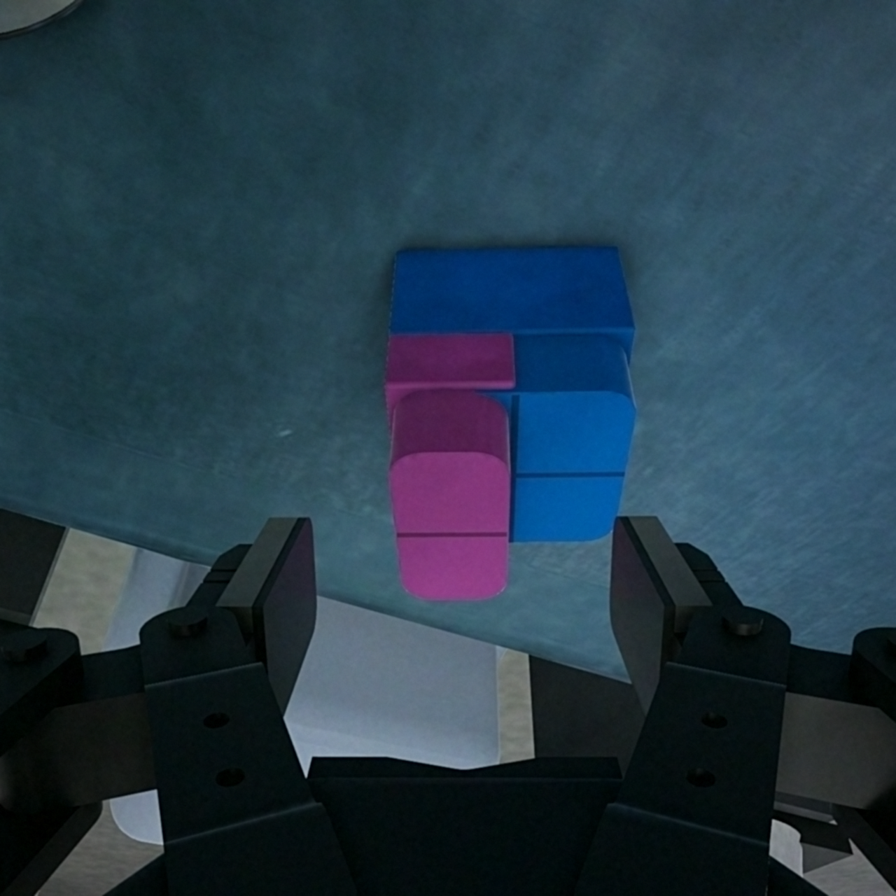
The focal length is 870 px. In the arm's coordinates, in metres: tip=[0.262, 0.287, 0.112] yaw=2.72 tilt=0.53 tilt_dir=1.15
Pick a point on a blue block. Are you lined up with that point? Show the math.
Blue block: pixel (591, 394)
Where the gripper would land: (461, 204)
Offset right in the picture ≈ 0.031 m
Offset up in the picture ≈ -0.016 m
Picture right, in the arm's axes = (cos(yaw), sin(yaw)) = (cos(2.72), sin(2.72)) = (-0.912, 0.409)
Picture up, in the arm's axes = (-sin(yaw), cos(yaw)) = (-0.409, -0.912)
Move = offset right × picture right + offset up × picture up = 0.031 × (-0.912, 0.409) + (-0.016) × (-0.409, -0.912) = (-0.022, 0.027) m
New position = tip + move = (0.262, 0.287) + (-0.022, 0.027) = (0.240, 0.314) m
Distance to move = √((-0.022)² + 0.027²) = 0.035 m
Lined up (within 0.02 m)? 0.035 ≥ 0.02, so no
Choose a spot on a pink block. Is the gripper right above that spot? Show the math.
Pink block: pixel (456, 517)
Where the gripper would land: (461, 204)
Offset right in the picture ≈ -0.001 m
Offset up in the picture ≈ -0.038 m
Picture right, in the arm's axes = (cos(yaw), sin(yaw)) = (cos(2.72), sin(2.72)) = (-0.912, 0.409)
Picture up, in the arm's axes = (-sin(yaw), cos(yaw)) = (-0.409, -0.912)
Move = offset right × picture right + offset up × picture up = -0.001 × (-0.912, 0.409) + (-0.038) × (-0.409, -0.912) = (0.016, 0.034) m
New position = tip + move = (0.262, 0.287) + (0.016, 0.034) = (0.278, 0.321) m
Distance to move = √(0.016² + 0.034²) = 0.038 m
Lined up (within 0.02 m)? 0.038 ≥ 0.02, so no
